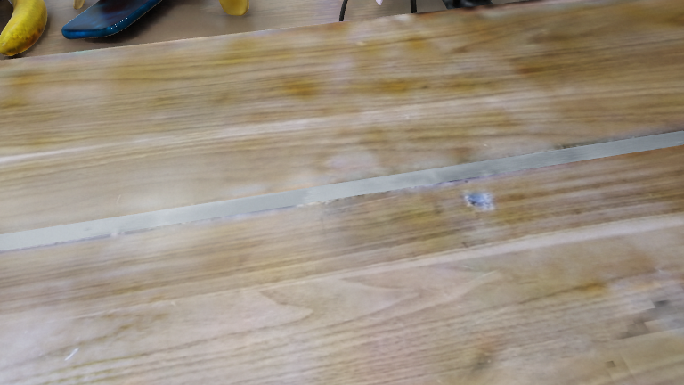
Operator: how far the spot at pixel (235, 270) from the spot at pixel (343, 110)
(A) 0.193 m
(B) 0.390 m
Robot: (A) 0.193 m
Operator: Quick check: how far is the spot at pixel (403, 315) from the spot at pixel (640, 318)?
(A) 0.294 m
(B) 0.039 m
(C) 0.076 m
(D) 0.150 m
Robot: (D) 0.150 m
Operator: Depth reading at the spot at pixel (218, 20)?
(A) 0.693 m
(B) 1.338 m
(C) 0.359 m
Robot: (A) 0.693 m
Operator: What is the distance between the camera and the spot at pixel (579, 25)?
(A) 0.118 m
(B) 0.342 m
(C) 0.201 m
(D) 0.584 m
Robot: (D) 0.584 m
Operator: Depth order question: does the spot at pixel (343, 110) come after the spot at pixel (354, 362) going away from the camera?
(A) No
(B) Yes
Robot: (B) Yes
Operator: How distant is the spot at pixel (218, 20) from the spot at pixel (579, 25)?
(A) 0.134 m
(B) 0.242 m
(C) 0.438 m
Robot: (C) 0.438 m
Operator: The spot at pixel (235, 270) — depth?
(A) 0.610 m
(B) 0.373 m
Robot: (B) 0.373 m
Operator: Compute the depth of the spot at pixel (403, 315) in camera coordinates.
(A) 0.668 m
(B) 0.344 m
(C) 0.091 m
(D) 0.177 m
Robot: (B) 0.344 m
